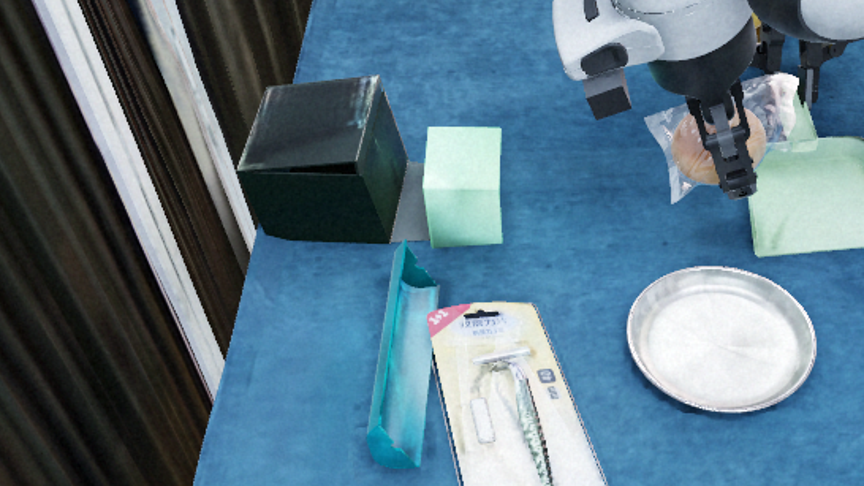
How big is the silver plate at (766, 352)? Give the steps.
Actual span: about 13.9 cm
Edges: (626, 339), (816, 339)
Span in the image = 816 - 626 = 190 px
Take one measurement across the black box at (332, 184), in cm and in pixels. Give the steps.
Actual span: about 13.7 cm
Edges: (325, 80), (336, 242)
Span in the image = sqrt((336 - 325)^2 + (242 - 80)^2) = 162 px
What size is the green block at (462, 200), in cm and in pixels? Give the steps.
Actual span: about 9.9 cm
Edges: (462, 126), (462, 246)
Span in the image = 246 - 126 = 120 px
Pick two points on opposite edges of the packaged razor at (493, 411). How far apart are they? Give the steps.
Actual span: about 9.4 cm
Edges: (449, 422), (570, 392)
Span in the image = sqrt((570 - 449)^2 + (422 - 392)^2) = 125 px
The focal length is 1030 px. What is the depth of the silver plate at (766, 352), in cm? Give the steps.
Distance = focal length * actual span / span in the image = 1030 * 13.9 / 190 = 75.4 cm
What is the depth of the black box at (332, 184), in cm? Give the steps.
Distance = focal length * actual span / span in the image = 1030 * 13.7 / 162 = 87.1 cm
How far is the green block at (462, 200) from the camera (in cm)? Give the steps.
Distance = focal length * actual span / span in the image = 1030 * 9.9 / 120 = 85.0 cm
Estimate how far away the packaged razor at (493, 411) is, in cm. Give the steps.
Distance = focal length * actual span / span in the image = 1030 * 9.4 / 125 = 77.5 cm
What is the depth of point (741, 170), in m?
0.738
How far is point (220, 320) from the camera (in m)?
1.326
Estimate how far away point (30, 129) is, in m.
0.670
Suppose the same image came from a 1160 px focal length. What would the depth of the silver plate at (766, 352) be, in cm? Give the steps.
Distance = focal length * actual span / span in the image = 1160 * 13.9 / 190 = 84.9 cm
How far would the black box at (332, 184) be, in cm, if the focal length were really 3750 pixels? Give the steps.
Distance = focal length * actual span / span in the image = 3750 * 13.7 / 162 = 317.1 cm
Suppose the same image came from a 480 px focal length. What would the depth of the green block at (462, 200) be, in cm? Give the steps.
Distance = focal length * actual span / span in the image = 480 * 9.9 / 120 = 39.6 cm
